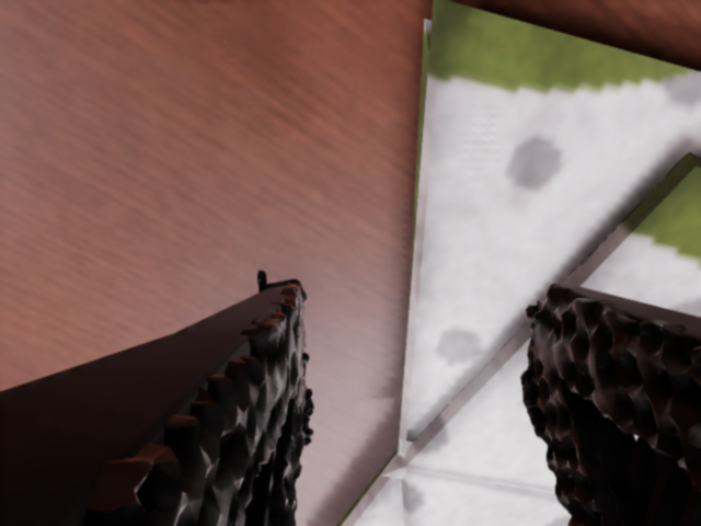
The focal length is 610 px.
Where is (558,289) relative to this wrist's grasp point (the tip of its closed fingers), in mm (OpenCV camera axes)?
(18, -5, -7)

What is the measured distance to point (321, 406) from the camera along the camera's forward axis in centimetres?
13.1

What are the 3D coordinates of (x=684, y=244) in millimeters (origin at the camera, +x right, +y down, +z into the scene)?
(53, -3, 98)

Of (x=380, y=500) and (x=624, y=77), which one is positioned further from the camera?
(x=380, y=500)

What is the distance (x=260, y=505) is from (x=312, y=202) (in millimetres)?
56

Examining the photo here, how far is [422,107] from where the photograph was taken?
0.097 meters

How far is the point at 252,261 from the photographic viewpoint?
0.375ft

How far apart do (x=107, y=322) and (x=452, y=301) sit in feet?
0.221

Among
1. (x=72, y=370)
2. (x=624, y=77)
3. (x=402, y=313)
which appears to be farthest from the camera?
(x=402, y=313)

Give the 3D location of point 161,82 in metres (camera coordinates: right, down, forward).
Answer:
(-0.030, -0.029, 0.098)

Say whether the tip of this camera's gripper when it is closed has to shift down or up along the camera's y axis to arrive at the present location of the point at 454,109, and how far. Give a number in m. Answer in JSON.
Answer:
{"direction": "up", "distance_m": 0.032}

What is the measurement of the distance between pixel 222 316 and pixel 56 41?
0.206 feet

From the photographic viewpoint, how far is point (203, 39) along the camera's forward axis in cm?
9.5

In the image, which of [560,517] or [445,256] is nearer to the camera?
[445,256]

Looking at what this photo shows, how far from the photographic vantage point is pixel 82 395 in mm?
35

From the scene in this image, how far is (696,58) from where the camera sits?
0.097m

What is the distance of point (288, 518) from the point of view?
69 mm

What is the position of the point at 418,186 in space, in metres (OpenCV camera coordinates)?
(0.011, -0.012, 0.099)

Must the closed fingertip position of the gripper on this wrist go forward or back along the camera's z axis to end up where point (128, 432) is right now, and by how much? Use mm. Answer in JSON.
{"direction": "back", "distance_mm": 58}

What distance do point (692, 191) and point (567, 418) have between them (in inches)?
1.69

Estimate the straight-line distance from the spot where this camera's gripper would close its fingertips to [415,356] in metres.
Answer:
0.027

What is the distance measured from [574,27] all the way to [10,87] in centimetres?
9.0

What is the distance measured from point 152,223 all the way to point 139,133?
0.017 m

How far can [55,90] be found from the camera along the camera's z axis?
99mm

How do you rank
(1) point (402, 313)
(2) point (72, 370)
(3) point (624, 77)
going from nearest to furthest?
(2) point (72, 370) → (3) point (624, 77) → (1) point (402, 313)

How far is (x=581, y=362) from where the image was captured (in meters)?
0.070

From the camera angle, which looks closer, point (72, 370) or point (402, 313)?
point (72, 370)
